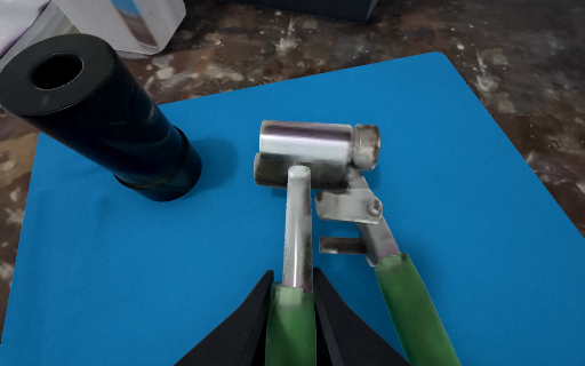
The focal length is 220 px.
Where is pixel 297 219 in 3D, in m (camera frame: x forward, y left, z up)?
(0.091, -0.002, -0.015)

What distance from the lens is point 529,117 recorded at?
176 mm

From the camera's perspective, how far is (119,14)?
0.533 ft

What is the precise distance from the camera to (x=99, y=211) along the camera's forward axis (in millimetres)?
139

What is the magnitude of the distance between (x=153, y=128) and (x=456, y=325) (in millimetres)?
181

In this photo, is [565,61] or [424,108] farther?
[565,61]

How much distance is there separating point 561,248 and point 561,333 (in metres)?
0.048

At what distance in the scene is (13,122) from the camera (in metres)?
0.167

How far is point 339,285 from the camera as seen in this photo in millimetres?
125

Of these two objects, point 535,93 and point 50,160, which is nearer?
point 50,160

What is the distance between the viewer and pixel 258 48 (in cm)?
20.1

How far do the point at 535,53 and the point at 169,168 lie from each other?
0.320 m

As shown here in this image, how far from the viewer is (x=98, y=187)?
14.6 centimetres

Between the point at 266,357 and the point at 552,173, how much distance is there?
218mm

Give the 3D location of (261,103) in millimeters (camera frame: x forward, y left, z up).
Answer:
(174, 24, 62)

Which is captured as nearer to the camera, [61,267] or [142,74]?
[61,267]

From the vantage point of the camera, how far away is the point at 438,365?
0.081 metres
